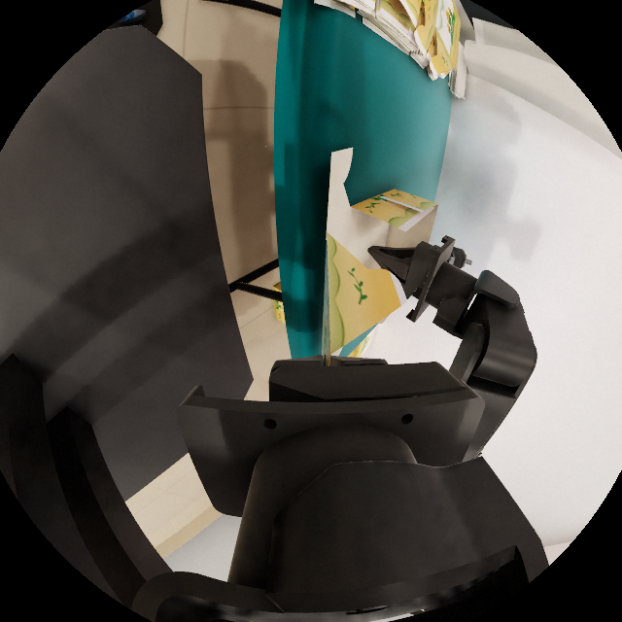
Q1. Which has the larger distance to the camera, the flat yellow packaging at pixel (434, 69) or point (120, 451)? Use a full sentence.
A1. From the camera's viewpoint, the farther of the flat yellow packaging at pixel (434, 69) and point (120, 451) is point (120, 451).

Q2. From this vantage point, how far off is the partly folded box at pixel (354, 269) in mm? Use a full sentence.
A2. The distance from the camera to the partly folded box at pixel (354, 269) is 159 mm.

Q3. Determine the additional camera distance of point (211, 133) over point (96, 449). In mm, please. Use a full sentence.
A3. From the viewpoint, point (211, 133) is farther than point (96, 449) by approximately 196 mm.

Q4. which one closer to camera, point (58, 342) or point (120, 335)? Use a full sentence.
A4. Between point (58, 342) and point (120, 335), the lens is nearest to point (58, 342).

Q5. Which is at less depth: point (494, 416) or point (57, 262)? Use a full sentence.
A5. Of point (494, 416) and point (57, 262), the shallower in depth is point (57, 262).

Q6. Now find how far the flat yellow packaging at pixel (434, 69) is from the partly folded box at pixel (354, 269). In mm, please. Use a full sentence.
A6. From the partly folded box at pixel (354, 269) to the flat yellow packaging at pixel (434, 69) it is 345 mm.

